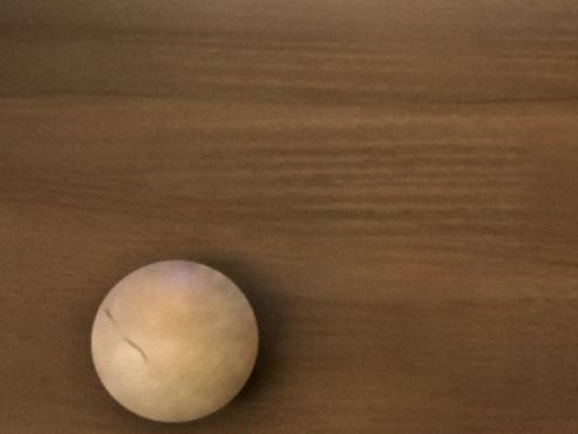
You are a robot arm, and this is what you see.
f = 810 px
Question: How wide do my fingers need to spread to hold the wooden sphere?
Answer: Around 4.0 cm.

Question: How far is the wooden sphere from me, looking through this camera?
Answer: Around 19.1 cm.

